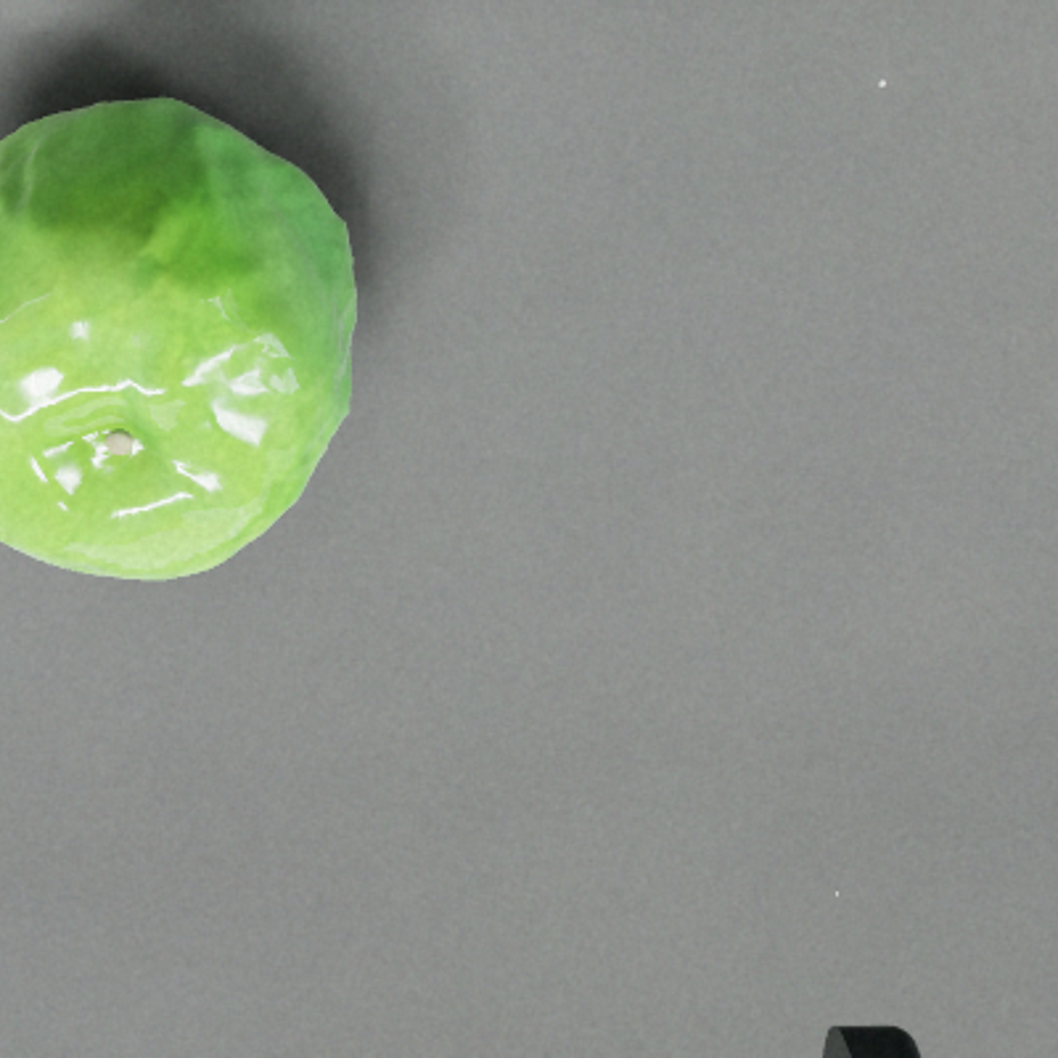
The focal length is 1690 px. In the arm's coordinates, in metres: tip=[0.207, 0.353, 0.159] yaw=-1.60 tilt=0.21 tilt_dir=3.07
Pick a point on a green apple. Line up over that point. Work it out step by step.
Green apple: pixel (56, 355)
Spot straight below the gripper: (356, 189)
Gap right in the image ≈ -0.044 m
Gap up in the image ≈ 0.004 m
Image right, in the arm's axes = (cos(yaw), sin(yaw)) = (cos(-1.60), sin(-1.60)) = (-0.029, -1.000)
Image up, in the arm's axes = (-sin(yaw), cos(yaw)) = (1.000, -0.029)
Move = gap right · image right + gap up · image up = -0.044 · (-0.029, -1.000) + 0.004 · (1.000, -0.029) = (0.005, 0.044) m
New position = tip + move = (0.207, 0.353) + (0.005, 0.044) = (0.212, 0.397) m
Length of the move = √(0.005² + 0.044²) = 0.044 m
Lined up already (within 0.02 m)? 0.044 ≥ 0.02, so no
